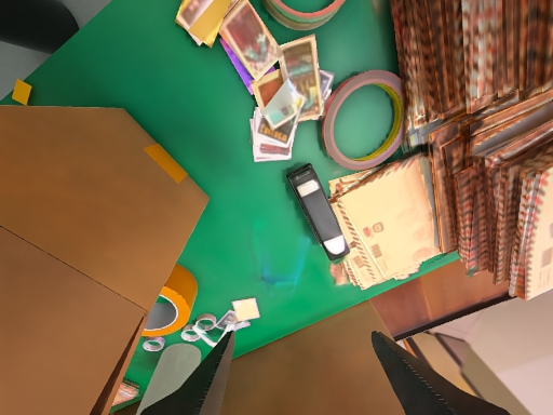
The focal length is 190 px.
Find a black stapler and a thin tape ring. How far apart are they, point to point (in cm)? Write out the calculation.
Black stapler: pixel (331, 231), depth ≈ 22.3 cm
Thin tape ring: pixel (401, 97), depth ≈ 19.7 cm
Gap in the image plane ≈ 15.5 cm
Depth gap = 22.3 - 19.7 = 2.6 cm
Distance = sqrt(gap in the image plane^2 + depth gap^2) = sqrt(15.5^2 + 2.6^2) = 15.7 cm
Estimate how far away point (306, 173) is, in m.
0.208
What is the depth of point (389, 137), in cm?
22.5
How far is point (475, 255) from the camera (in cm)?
24.5
